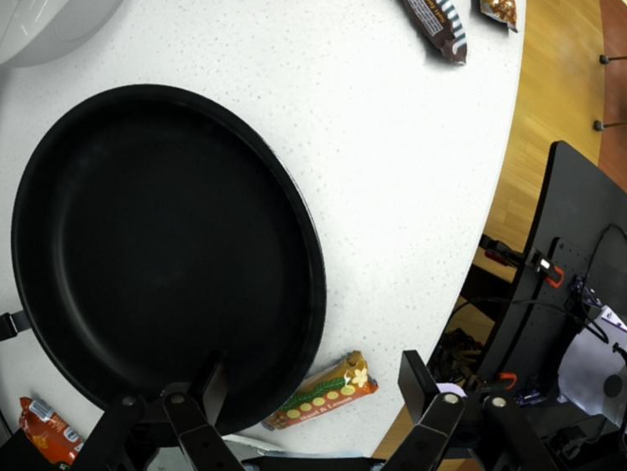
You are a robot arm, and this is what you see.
Looking through the camera, the orange snack bar at 345,391 is about 9.1 inches away.
The range from the camera to the red chip bag at 38,431 is 8.8 inches.
The spot at 131,396 sits 3.4 inches from the camera.
The black frying pan at 174,266 has a depth from the camera of 9.2 inches.
Between the spot at 530,36 and the spot at 116,141, the one more in the foreground is the spot at 116,141.
The distance from the red chip bag at 38,431 to the spot at 530,36 is 80.7 inches.
The spot at 77,310 lies at roughly 9.3 inches from the camera.
In the real scene, the spot at 599,254 and the orange snack bar at 345,391 are separated by 20.2 inches, point to point.
